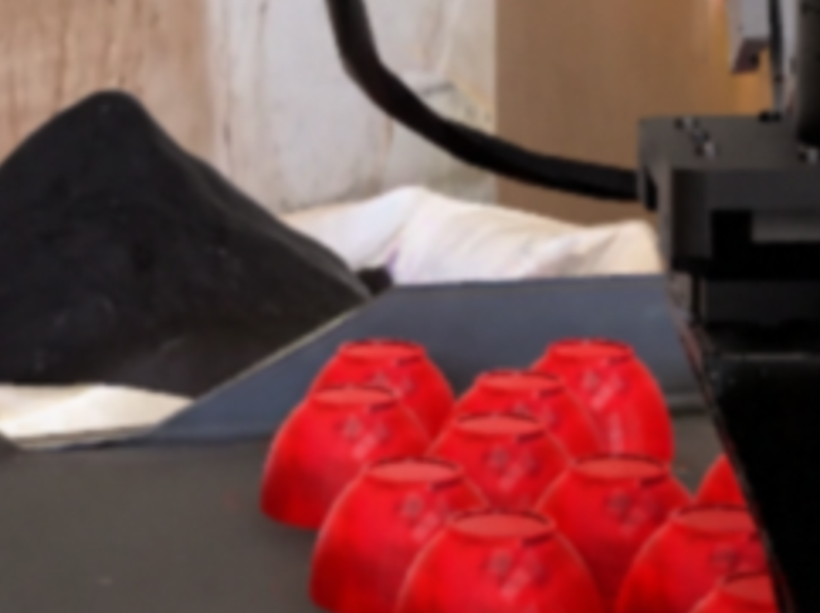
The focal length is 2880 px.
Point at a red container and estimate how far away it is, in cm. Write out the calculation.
Location: (469, 580)
Edge pixels: (399, 599), (599, 599)
Size in the image = 599 − 399 = 200 px
Real size ≈ 3.7 cm
Depth = focal length × real size / size in the image = 2880 × 3.7 / 200 = 53.3 cm
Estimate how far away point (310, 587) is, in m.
0.58
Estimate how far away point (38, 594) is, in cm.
58.3
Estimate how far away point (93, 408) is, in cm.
81.1
